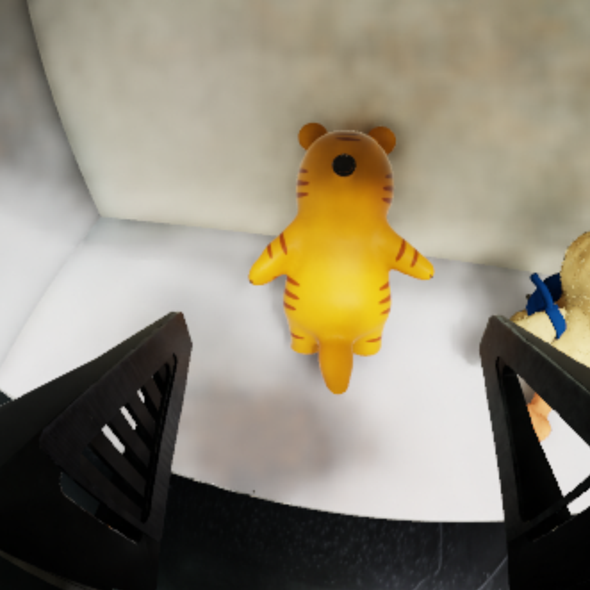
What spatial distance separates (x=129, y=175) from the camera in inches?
11.20

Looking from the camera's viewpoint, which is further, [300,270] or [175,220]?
[175,220]

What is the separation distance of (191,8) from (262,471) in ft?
0.91

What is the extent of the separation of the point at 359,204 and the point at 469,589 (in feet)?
0.98

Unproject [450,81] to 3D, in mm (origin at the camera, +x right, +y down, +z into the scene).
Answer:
(88, -123, 168)

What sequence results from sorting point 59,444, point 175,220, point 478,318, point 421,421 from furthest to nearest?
point 175,220
point 478,318
point 421,421
point 59,444

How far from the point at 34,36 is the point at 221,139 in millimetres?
193

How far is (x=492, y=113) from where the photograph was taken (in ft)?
0.57

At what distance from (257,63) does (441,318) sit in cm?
21.3

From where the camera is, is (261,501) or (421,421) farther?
(261,501)

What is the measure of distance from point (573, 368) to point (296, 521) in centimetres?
25.4

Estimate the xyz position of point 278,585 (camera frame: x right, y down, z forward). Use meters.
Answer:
(-0.017, 0.221, 0.212)

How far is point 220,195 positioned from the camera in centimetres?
28.1

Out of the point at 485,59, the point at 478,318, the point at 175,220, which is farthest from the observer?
the point at 175,220

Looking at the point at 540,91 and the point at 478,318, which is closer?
the point at 540,91

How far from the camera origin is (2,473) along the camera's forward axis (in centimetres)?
3.4

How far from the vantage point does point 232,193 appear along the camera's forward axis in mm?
277

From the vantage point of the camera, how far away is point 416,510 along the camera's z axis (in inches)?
6.59

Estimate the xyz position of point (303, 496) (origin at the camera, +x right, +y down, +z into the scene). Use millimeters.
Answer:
(3, 112, 178)

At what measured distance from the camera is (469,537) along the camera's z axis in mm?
220

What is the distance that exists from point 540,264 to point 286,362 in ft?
0.74

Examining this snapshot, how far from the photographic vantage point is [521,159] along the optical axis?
0.629ft

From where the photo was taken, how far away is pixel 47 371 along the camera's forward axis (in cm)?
22.9
